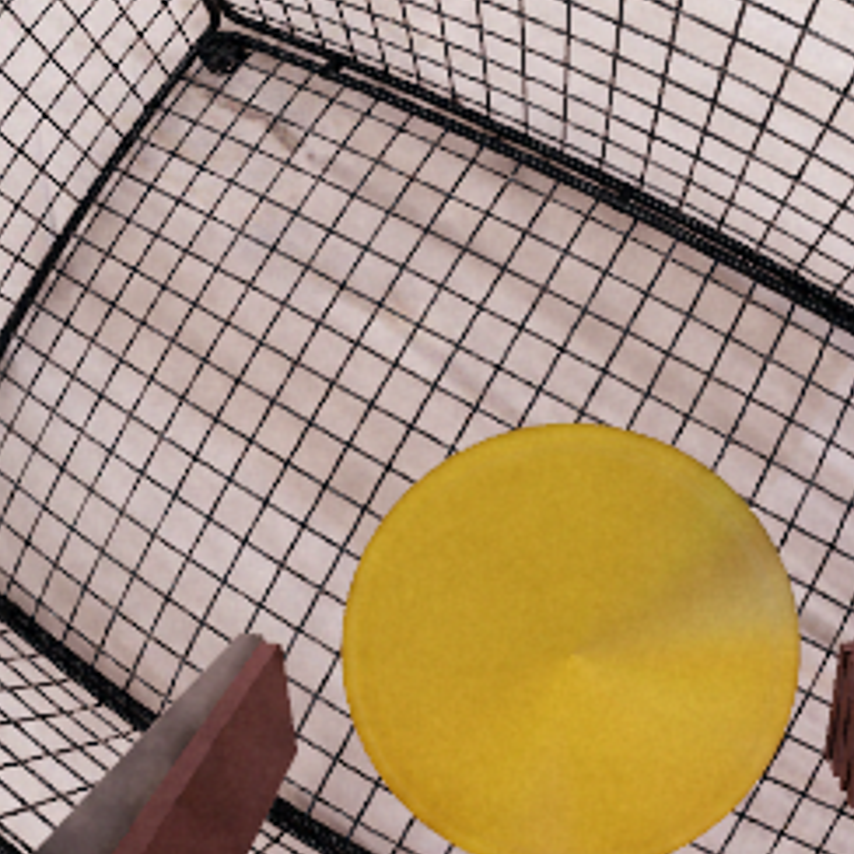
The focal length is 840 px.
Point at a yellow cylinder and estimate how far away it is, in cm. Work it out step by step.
Pixel: (663, 666)
Edges: (409, 488), (731, 810)
Apparent span = sqrt((731 - 409)**2 + (810 - 488)**2) = 455 px
Real span ~ 5.9 cm
Depth = focal length * real span / apparent span = 840 * 5.9 / 455 = 10.9 cm
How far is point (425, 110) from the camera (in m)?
0.240
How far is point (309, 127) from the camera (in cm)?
23.9
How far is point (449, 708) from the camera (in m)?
0.102
